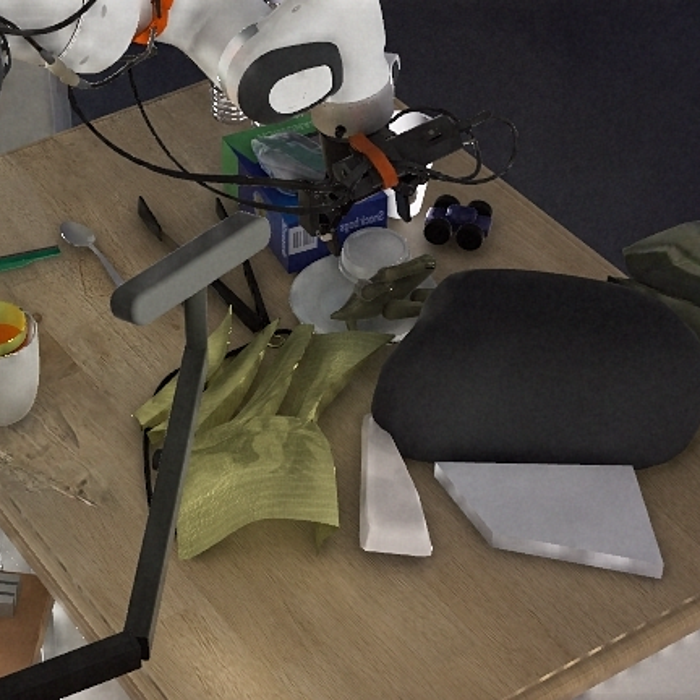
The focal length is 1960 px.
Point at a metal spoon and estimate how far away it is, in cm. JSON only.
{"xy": [68, 229], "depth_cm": 233.8}
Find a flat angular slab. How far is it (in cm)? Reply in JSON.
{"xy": [563, 511], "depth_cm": 193.5}
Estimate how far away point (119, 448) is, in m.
2.054
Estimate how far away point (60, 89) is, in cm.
280.1
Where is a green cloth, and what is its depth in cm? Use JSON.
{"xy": [264, 452], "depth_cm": 195.1}
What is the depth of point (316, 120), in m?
2.055
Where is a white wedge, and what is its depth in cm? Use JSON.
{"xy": [397, 506], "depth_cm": 193.3}
